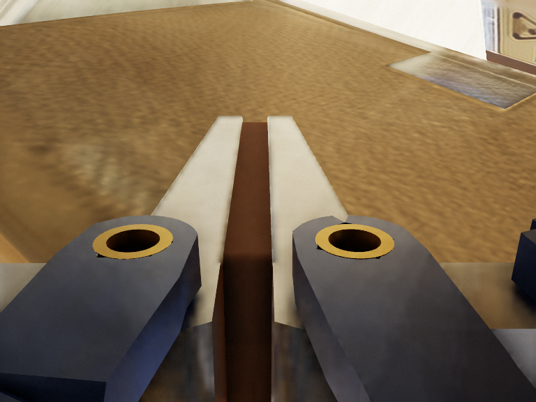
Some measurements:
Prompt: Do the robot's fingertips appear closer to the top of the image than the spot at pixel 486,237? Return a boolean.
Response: True

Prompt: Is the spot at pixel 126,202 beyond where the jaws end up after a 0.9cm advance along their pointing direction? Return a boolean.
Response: True

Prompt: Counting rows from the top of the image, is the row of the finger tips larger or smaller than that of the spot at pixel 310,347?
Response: Smaller

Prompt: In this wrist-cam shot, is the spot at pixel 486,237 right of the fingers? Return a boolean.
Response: True

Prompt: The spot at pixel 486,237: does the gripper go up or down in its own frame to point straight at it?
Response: Down

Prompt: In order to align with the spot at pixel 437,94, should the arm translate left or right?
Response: Right

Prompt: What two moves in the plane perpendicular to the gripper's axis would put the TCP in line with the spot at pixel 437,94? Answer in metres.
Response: 0.07m to the right and 0.01m down

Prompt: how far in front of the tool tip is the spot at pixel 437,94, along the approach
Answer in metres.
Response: 0.13m

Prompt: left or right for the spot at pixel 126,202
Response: Left

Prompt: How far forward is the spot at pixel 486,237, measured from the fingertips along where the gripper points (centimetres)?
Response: 3cm

